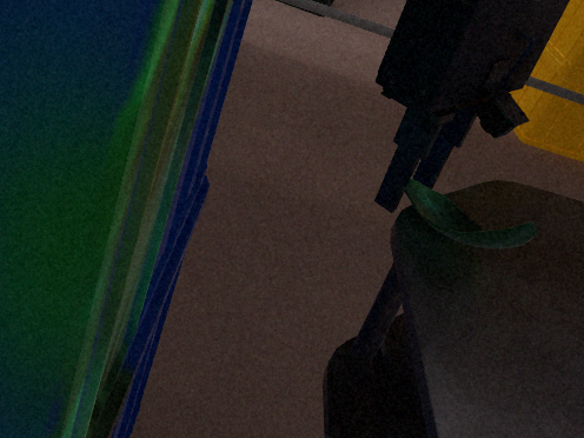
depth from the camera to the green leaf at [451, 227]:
50.8 centimetres
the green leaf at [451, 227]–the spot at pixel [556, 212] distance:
14.6 centimetres
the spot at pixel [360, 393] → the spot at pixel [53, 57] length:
42.5 centimetres
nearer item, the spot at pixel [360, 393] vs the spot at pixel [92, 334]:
the spot at pixel [92, 334]
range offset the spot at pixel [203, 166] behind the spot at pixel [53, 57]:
39.8 centimetres
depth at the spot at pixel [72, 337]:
24.9 centimetres
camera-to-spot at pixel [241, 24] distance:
52.2 centimetres
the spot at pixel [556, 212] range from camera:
60.3 centimetres
